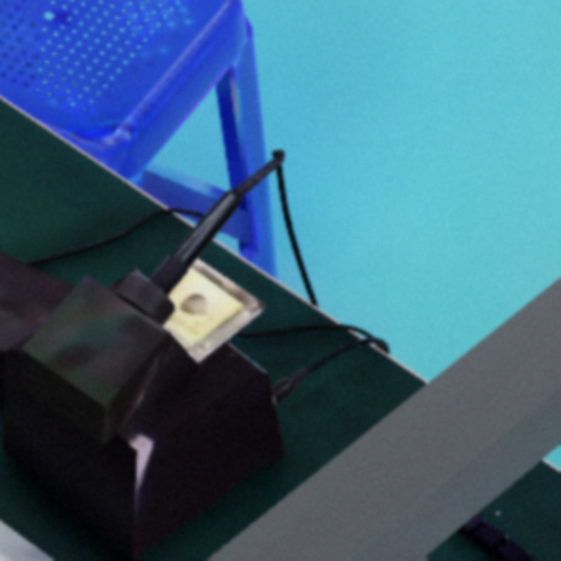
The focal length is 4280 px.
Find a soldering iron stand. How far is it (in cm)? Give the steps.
Location: (107, 366)
Edges: (82, 278), (180, 386)
Span in pixels = sqrt((180 - 82)**2 + (386 - 278)**2) = 146 px
True span ~ 9.4 cm
Distance from the camera = focal length * true span / span in pixels = 4280 * 9.4 / 146 = 275.6 cm
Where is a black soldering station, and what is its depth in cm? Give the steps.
Location: (237, 398)
Edges: (4, 443), (283, 454)
Span in pixels = sqrt((283 - 4)**2 + (454 - 443)**2) = 279 px
True span ~ 18.6 cm
Distance from the camera = focal length * true span / span in pixels = 4280 * 18.6 / 279 = 285.3 cm
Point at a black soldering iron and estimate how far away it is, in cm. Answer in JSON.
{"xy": [188, 254], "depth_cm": 275.8}
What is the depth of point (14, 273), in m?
2.92
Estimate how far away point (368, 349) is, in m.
2.93
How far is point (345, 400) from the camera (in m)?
2.90
